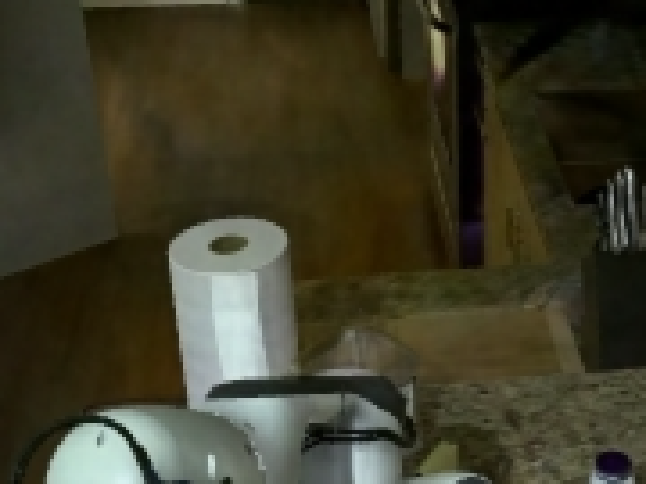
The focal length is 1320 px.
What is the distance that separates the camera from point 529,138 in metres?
2.618

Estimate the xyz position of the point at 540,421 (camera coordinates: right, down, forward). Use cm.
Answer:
(27.5, 23.0, 166.3)

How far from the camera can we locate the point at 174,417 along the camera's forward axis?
2.726 feet

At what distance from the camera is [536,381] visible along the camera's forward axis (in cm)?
173.6

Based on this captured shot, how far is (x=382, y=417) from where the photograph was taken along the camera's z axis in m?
1.103

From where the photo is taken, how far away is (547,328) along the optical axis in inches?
79.05

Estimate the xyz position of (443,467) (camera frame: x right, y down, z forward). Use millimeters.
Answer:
(137, 259, 1508)

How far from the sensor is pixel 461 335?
79.01 inches

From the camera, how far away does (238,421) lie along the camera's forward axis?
2.981 feet

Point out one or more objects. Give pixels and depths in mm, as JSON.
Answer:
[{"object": "white paper towel roll", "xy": [227, 267], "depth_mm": 1494}]

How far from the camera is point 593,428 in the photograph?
1642mm
